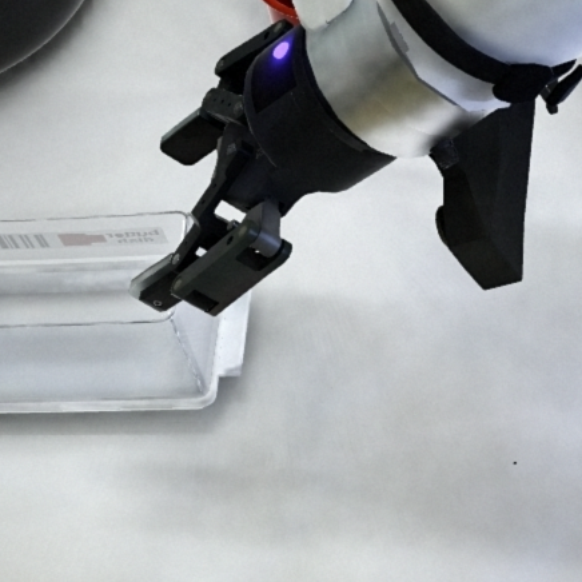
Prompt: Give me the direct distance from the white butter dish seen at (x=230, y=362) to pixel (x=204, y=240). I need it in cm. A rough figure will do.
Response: 14 centimeters

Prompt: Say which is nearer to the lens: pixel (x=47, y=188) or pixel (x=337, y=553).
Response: pixel (x=337, y=553)

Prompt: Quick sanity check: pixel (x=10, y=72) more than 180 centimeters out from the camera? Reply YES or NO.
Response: NO

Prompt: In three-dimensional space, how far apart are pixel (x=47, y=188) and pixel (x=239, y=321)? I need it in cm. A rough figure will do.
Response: 18 centimeters

